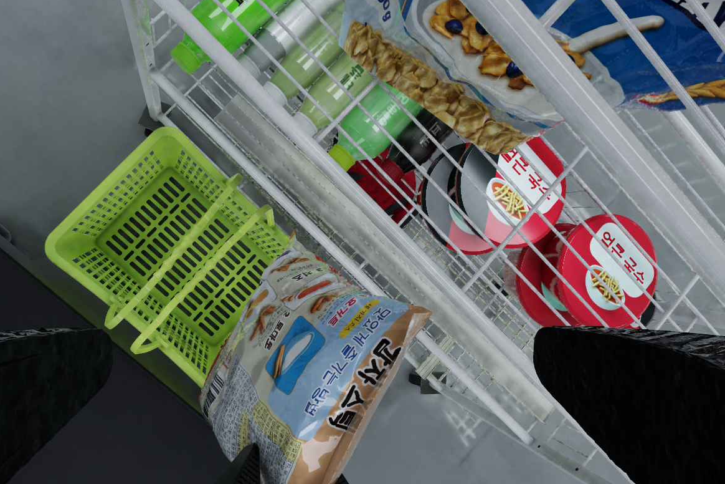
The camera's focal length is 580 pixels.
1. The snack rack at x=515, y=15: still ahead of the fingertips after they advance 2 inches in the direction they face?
no
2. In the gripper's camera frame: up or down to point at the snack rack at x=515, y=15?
up
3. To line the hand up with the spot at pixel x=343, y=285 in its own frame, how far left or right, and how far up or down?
0.4 inches right, 1.3 inches down
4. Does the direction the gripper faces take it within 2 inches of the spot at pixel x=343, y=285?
yes
